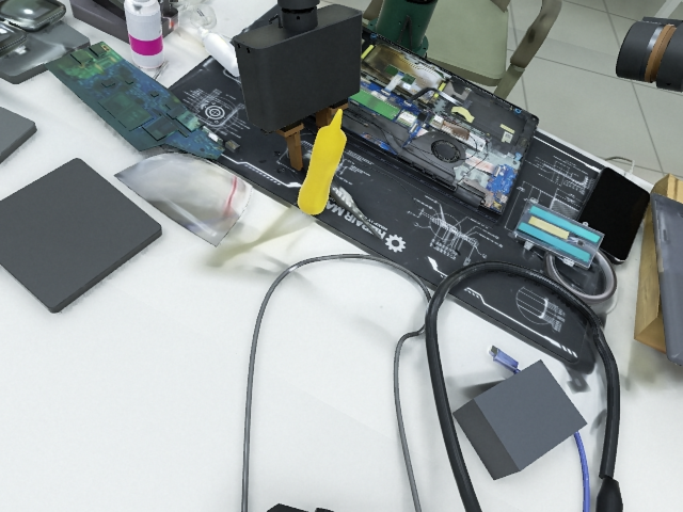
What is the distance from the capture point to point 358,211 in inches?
23.71

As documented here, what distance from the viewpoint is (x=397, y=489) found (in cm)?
45.9

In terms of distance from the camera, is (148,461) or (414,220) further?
(414,220)

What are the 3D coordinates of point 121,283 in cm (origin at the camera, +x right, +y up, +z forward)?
(-21.8, -2.7, 50.5)

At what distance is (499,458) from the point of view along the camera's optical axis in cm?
46.0

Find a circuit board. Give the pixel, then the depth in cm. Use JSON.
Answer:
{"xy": [121, 88], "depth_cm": 60.4}

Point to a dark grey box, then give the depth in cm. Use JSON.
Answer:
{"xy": [510, 445], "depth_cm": 45.0}

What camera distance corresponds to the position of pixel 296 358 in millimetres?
502

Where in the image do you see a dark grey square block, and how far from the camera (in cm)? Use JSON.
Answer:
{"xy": [45, 252], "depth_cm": 49.0}

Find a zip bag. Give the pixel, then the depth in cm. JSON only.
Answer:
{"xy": [209, 218], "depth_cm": 55.8}

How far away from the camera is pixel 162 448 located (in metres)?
0.435

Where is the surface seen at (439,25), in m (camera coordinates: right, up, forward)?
(0.310, 0.734, 1.622)

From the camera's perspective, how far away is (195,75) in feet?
2.226

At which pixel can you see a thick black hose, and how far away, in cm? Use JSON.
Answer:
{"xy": [592, 320], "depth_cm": 58.8}

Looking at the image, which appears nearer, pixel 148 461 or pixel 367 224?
pixel 148 461

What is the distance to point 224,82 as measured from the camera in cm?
68.3

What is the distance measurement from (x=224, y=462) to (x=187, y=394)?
69mm

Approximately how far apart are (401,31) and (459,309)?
644 millimetres

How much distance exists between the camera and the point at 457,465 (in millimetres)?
431

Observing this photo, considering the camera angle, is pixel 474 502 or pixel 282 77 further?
pixel 282 77

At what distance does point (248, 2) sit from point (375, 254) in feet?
1.559

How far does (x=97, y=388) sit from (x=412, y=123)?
49.5 centimetres
